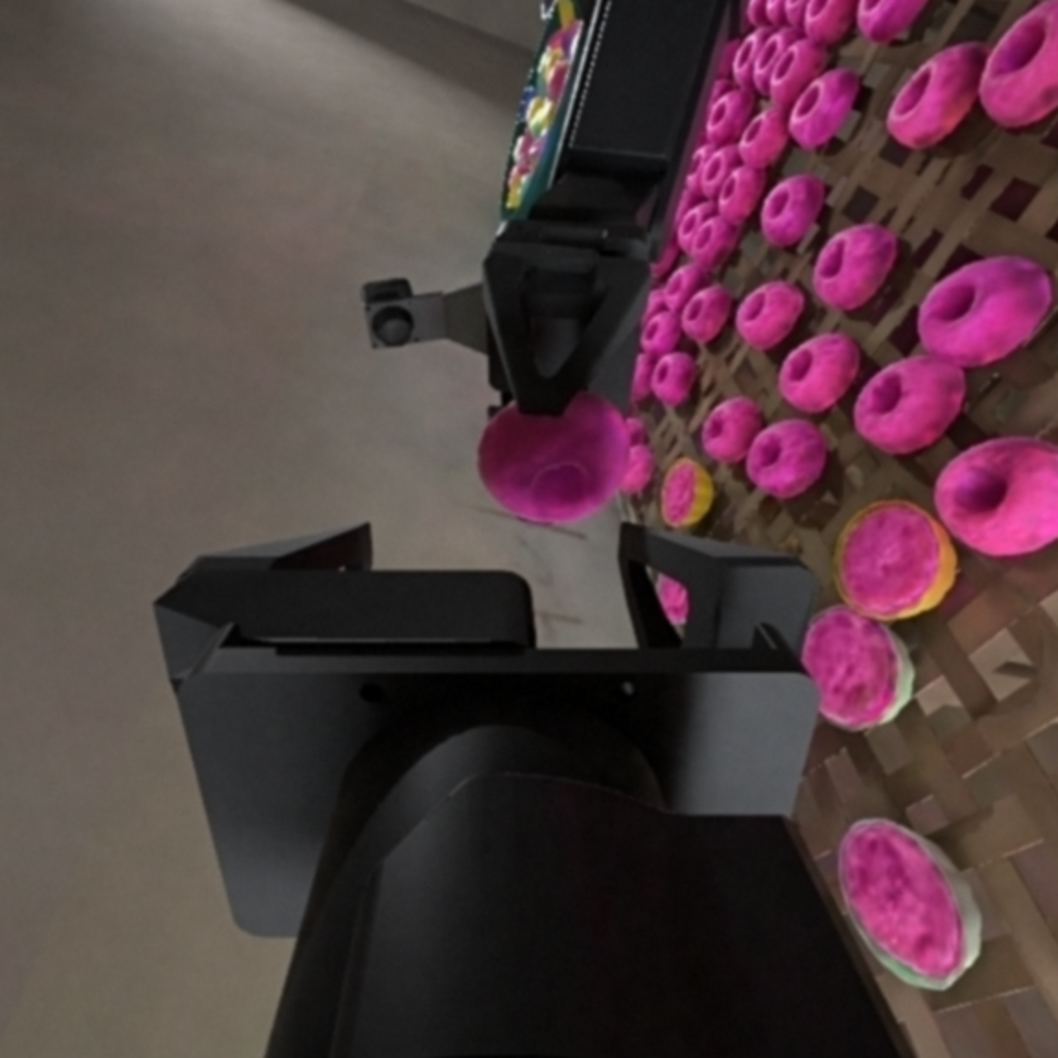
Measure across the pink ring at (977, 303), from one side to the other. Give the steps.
Actual size: about 5.3 cm
Edges: (968, 265), (1002, 357)
Size in pixels = sqrt((1002 - 968)^2 + (357 - 265)^2) = 98 px
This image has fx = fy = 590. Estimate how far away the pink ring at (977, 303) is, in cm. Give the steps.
Distance from the camera = focal length * actual size / size in pixels = 590 * 5.3 / 98 = 31.9 cm
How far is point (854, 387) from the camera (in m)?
0.40
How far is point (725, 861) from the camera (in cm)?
6.7
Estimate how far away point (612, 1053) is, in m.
0.05
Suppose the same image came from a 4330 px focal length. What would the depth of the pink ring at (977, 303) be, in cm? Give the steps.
Distance from the camera = focal length * actual size / size in pixels = 4330 * 5.3 / 98 = 234.2 cm
